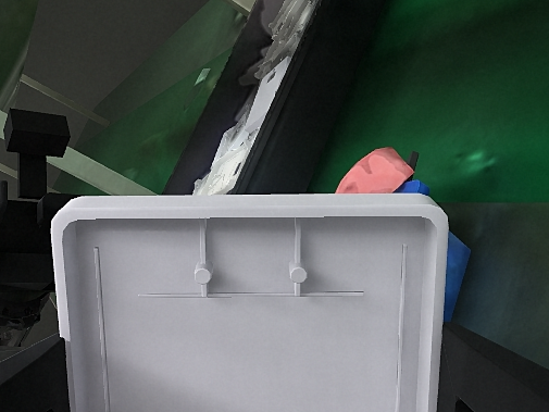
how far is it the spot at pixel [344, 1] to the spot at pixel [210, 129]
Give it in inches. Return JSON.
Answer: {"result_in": 13.4}
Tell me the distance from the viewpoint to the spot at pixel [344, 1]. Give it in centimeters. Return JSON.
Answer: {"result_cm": 77.6}
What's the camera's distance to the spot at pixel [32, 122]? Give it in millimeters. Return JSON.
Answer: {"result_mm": 497}
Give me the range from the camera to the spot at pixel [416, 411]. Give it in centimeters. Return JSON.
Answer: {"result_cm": 13.2}
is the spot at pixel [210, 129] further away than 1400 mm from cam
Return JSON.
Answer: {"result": false}
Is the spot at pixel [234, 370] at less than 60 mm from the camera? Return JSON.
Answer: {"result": false}
